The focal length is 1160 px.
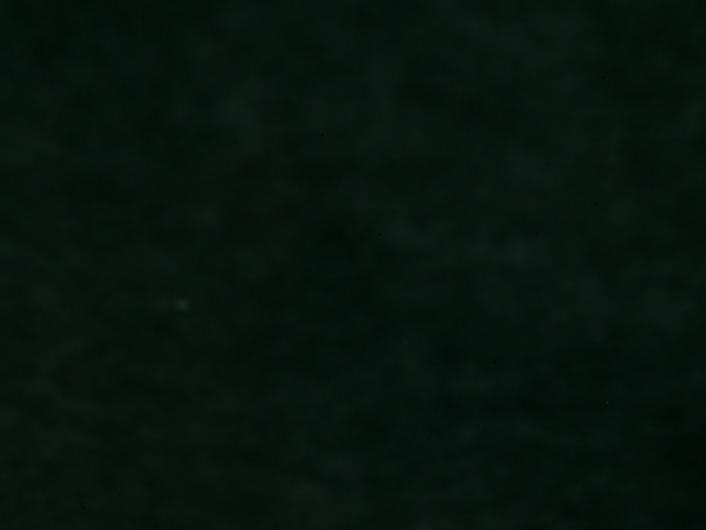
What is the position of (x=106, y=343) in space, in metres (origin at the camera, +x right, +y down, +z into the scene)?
(-0.051, 0.016, 0.240)

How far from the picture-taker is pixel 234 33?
0.21 meters

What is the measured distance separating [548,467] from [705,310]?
0.164 feet

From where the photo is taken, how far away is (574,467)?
9.98 inches

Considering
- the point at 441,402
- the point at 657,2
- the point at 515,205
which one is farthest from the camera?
the point at 441,402

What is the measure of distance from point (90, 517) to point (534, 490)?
100 mm

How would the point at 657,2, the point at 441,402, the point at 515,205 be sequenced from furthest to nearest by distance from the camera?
the point at 441,402 → the point at 515,205 → the point at 657,2

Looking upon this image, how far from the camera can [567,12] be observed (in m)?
0.20

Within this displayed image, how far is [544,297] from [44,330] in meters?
0.10

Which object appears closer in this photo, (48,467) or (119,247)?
(119,247)

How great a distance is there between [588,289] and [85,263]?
3.94 inches

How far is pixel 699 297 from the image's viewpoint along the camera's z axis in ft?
0.76

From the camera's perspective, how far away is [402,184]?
0.723 ft

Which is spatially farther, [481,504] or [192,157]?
[481,504]

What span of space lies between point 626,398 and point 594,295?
2.7cm

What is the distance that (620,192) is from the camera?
220 mm

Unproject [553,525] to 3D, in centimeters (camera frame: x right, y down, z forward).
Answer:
(4.6, 5.9, 26.2)

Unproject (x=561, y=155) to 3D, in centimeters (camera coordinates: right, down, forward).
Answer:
(3.9, -2.0, 21.6)

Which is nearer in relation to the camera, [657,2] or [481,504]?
[657,2]

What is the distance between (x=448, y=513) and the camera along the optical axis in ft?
0.86

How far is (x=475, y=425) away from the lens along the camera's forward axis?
248 mm

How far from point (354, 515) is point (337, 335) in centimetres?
4.9

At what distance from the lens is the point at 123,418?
0.25 m
